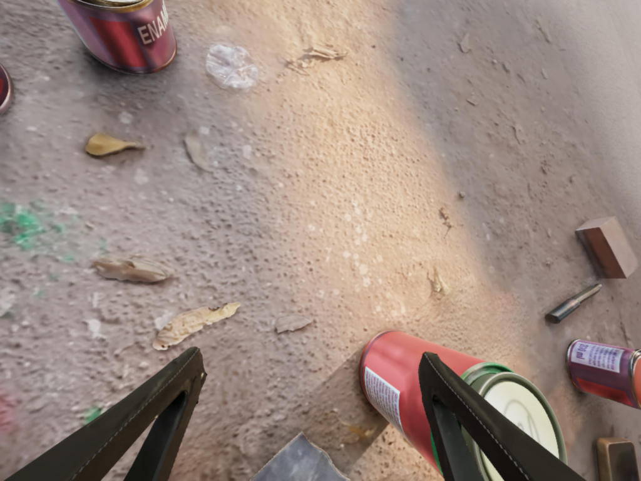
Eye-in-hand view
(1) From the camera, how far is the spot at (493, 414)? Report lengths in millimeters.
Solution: 63
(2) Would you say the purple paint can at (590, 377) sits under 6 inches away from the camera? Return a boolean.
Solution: False
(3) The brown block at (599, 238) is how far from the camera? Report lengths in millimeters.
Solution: 405
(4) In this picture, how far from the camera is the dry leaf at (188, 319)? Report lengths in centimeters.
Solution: 20.8
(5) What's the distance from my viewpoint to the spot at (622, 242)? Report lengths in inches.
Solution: 16.0
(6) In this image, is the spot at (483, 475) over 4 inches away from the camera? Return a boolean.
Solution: True
